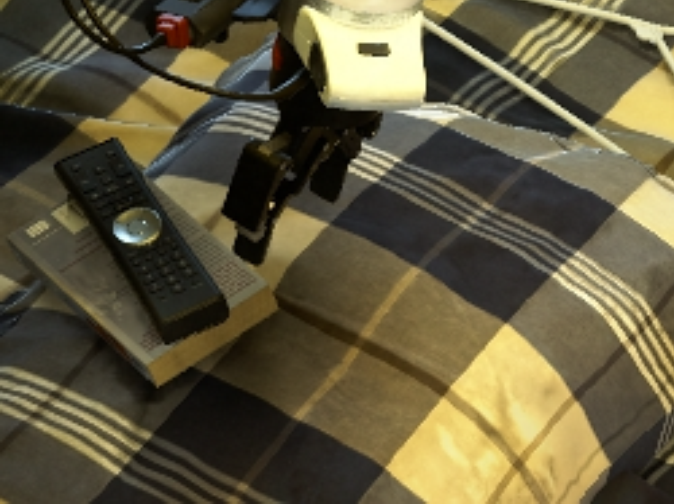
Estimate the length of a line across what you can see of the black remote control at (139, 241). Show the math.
True span ≈ 4.9 cm
Edges: (113, 259), (172, 221)
Span in the image = √((172 - 113)² + (259 - 221)²) = 70 px
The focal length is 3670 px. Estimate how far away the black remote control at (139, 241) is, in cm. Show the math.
Depth = focal length · true span / span in the image = 3670 · 4.9 / 70 = 256.9 cm
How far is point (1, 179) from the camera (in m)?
2.842
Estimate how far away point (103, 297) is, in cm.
253.2
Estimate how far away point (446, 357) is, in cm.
255.6
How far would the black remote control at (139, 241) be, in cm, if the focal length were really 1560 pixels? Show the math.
Depth = focal length · true span / span in the image = 1560 · 4.9 / 70 = 109.2 cm
